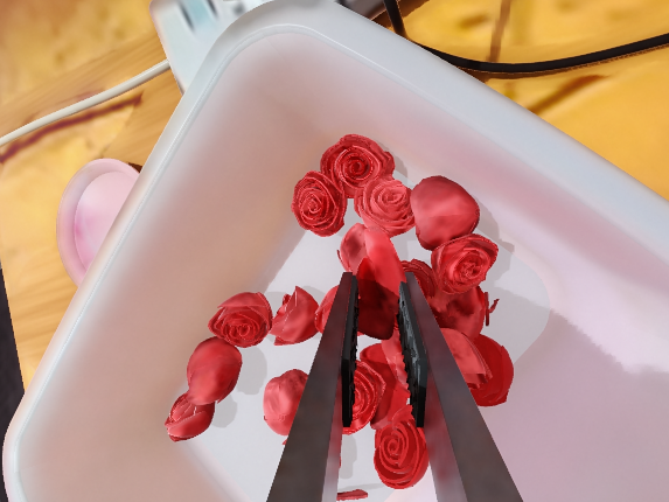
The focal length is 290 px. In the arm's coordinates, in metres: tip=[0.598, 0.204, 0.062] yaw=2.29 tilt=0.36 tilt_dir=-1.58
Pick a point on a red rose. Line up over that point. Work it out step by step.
Red rose: pixel (321, 217)
Spot straight below the gripper: (384, 290)
Error right in the picture: about -0.036 m
Error up in the picture: about 0.035 m
Picture right, in the arm's axes = (cos(yaw), sin(yaw)) = (cos(2.29), sin(2.29)) = (-0.659, 0.752)
Picture up, in the arm's axes = (-sin(yaw), cos(yaw)) = (-0.752, -0.659)
Move = error right * picture right + error up * picture up = -0.036 * (-0.659, 0.752) + 0.035 * (-0.752, -0.659) = (-0.003, -0.050) m
New position = tip + move = (0.598, 0.204) + (-0.003, -0.050) = (0.595, 0.154) m
Distance to move = sqrt((-0.003)^2 + (-0.050)^2) = 0.050 m
Lined up before moving (within 0.02 m)? 0.050 >= 0.02, so no
